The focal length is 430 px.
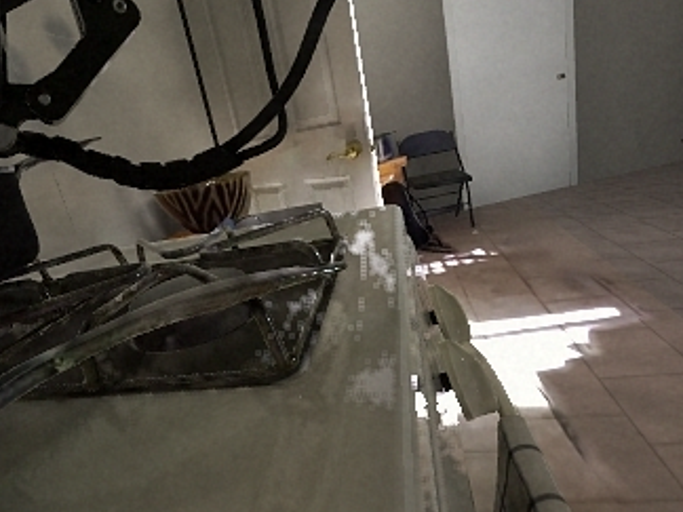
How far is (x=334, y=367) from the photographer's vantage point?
18.6 cm

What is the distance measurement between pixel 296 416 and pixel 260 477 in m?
0.029

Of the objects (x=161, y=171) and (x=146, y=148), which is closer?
(x=161, y=171)

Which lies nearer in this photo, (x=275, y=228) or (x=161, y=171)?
(x=161, y=171)

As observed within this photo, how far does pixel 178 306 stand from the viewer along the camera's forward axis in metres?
0.175

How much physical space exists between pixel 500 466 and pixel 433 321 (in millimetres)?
113

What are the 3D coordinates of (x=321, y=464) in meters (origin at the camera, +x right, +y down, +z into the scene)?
(-0.008, 0.064, 0.133)

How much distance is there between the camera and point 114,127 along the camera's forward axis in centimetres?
121.2

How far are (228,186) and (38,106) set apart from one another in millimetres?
1115

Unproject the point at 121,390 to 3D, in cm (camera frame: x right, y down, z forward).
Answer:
(-11.4, 6.9, 21.2)

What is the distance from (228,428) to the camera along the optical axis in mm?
170

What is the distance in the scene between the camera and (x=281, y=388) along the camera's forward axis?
0.190 m

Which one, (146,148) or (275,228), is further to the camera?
(146,148)

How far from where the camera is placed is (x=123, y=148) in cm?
123.9

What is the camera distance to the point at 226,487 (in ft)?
0.465

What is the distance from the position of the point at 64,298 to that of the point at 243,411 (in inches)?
6.55

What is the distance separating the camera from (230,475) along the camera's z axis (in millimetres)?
147
